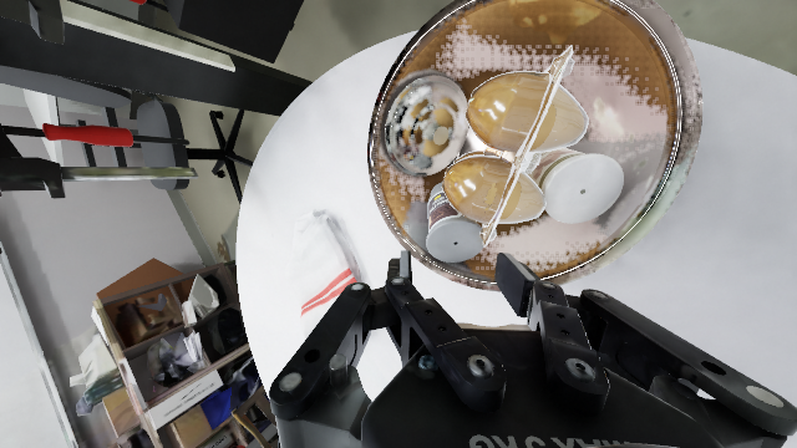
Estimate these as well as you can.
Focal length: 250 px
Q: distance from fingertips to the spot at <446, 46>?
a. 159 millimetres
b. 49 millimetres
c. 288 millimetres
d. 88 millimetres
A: a. 159 millimetres
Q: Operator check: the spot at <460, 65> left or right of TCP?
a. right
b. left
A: a. right
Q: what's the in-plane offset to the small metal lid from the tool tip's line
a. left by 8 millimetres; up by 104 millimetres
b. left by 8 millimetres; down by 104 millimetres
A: a. left by 8 millimetres; up by 104 millimetres
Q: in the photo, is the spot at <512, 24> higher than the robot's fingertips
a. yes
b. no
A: a. yes
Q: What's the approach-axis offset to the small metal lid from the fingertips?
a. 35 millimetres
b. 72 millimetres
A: b. 72 millimetres
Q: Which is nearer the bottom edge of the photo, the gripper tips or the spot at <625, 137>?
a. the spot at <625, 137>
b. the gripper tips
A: b. the gripper tips
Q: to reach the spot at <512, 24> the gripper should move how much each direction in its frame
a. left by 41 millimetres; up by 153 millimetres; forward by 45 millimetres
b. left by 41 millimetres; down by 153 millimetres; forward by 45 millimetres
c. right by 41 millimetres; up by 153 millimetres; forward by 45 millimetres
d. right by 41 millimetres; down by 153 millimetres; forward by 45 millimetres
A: c. right by 41 millimetres; up by 153 millimetres; forward by 45 millimetres
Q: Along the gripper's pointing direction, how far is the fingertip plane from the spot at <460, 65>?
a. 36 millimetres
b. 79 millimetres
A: b. 79 millimetres
